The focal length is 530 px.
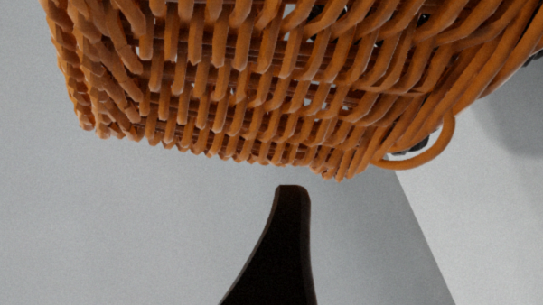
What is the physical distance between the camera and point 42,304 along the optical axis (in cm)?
29.5

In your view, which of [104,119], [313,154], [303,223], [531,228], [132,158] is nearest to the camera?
[303,223]

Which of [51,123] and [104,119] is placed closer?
[104,119]

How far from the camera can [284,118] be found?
15.8cm

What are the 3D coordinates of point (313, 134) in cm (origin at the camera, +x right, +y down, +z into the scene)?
(1.3, -0.6, 16.4)

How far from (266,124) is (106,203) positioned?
203mm

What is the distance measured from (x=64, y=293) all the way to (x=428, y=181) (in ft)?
0.735

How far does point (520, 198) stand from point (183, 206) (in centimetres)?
19.6

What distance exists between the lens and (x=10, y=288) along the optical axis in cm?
29.6

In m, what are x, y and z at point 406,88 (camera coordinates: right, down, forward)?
(0.031, -0.015, 0.123)

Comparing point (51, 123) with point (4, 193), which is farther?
point (51, 123)

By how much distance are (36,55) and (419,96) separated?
317 mm

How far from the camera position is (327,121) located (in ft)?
0.507

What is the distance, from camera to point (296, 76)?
0.415ft

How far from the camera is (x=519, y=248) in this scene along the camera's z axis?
0.875 ft

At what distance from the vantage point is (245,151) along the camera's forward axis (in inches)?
6.85

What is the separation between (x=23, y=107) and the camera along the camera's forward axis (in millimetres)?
350
